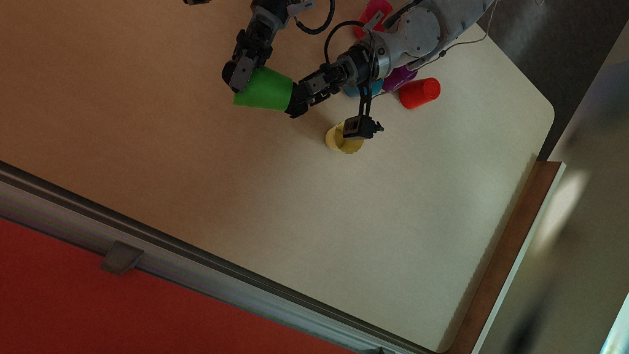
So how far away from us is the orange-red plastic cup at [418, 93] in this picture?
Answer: 675 mm
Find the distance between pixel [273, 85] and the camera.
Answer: 407 mm
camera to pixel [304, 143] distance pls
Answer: 663 mm
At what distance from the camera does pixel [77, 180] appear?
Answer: 526 mm
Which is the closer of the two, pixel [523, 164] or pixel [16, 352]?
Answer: Pixel [16, 352]
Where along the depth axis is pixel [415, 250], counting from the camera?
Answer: 793 mm
